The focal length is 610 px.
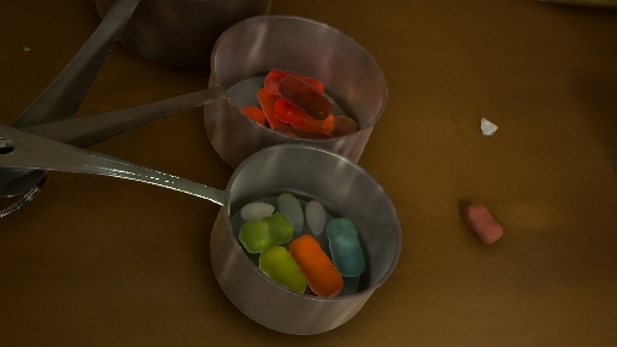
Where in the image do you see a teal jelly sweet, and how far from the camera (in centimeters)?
[342, 247], 21.7 centimeters

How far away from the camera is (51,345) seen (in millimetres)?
183

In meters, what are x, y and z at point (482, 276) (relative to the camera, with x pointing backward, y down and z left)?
(-0.238, 0.040, -0.068)

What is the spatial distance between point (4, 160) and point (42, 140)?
13 millimetres

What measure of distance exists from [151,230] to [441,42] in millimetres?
194

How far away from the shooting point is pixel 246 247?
8.27 inches

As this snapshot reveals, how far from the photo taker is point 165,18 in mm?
244

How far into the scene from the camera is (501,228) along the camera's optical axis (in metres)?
0.247

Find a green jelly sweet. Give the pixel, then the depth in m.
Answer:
(251, 234), 0.209 m

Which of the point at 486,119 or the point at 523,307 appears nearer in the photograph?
the point at 523,307

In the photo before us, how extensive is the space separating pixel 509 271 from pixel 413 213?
4.4 cm

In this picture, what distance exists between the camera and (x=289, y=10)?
12.37 inches

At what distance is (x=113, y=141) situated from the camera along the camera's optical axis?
236 millimetres

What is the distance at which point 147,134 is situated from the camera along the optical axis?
0.242m

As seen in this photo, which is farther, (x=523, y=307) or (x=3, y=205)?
(x=523, y=307)

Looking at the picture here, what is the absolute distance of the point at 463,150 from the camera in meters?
0.280

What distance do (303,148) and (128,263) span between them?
7.2cm

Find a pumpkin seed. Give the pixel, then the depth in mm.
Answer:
(318,213), 230 mm

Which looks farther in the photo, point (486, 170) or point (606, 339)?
point (486, 170)

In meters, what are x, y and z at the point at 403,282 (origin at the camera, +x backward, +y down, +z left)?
(-0.227, 0.041, -0.035)
